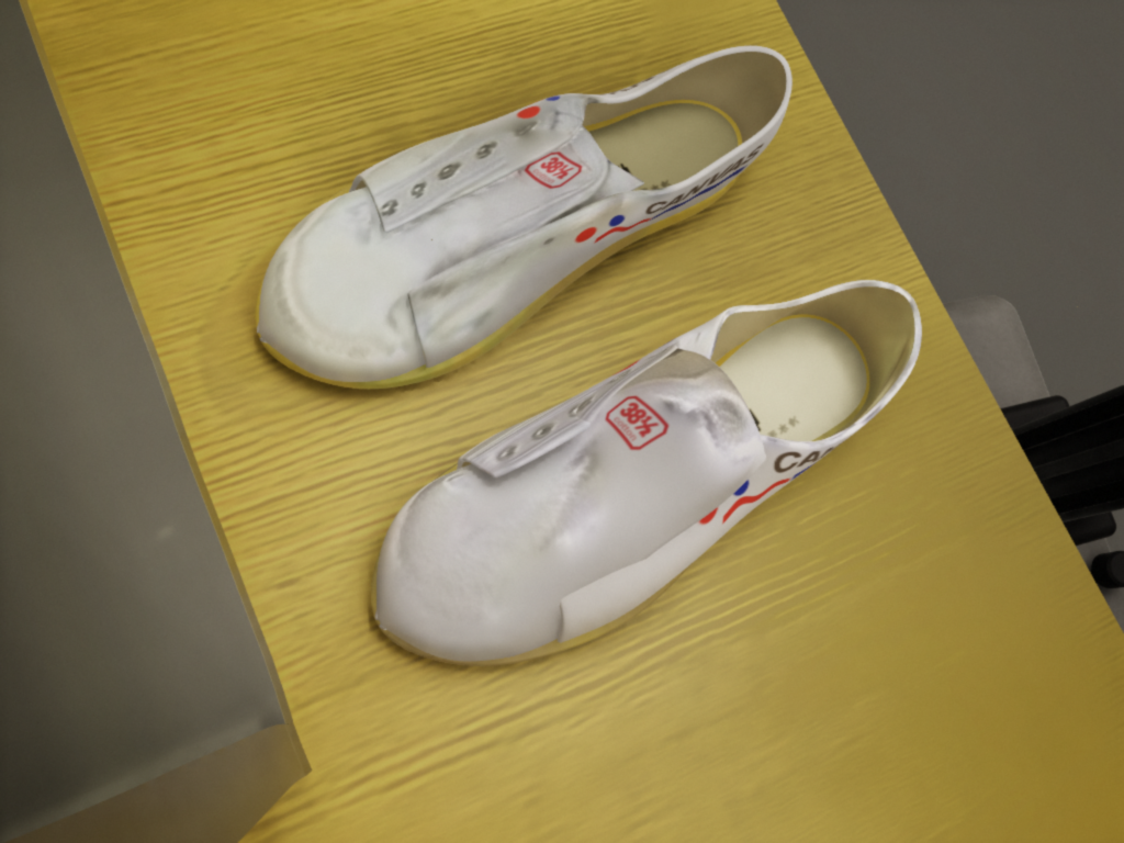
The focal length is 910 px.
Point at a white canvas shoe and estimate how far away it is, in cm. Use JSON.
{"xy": [503, 552], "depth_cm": 34.8}
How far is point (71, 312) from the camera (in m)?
0.267
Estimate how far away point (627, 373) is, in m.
0.351
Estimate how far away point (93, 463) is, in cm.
25.6
